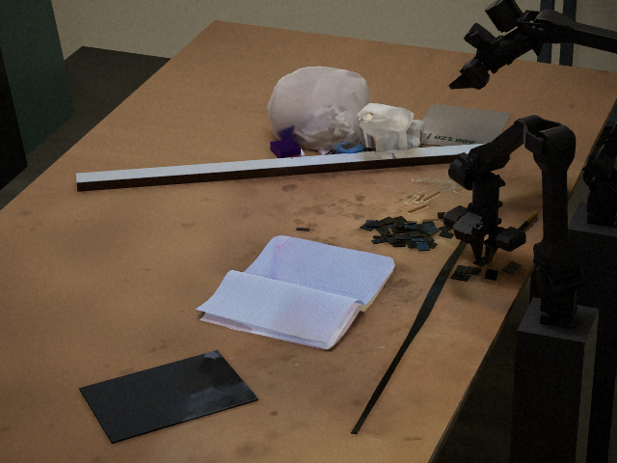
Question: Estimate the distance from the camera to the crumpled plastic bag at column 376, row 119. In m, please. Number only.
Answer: 4.03

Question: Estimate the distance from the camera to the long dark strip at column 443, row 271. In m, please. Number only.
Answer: 3.65

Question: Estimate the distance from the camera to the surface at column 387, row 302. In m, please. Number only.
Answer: 3.54

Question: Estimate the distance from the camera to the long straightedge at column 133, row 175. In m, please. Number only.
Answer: 4.02

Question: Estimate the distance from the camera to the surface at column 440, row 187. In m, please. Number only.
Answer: 4.00

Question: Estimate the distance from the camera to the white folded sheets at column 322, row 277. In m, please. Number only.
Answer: 3.61

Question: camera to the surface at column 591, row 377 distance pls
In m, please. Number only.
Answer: 3.57

